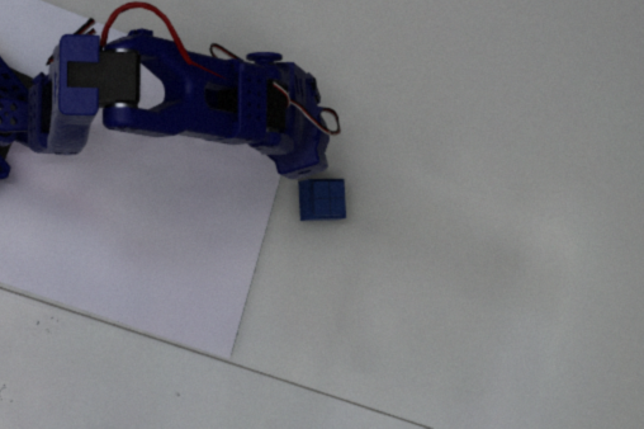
the blue block span across ... 0.1 feet.
the blue block z-depth ... 4.5 feet.
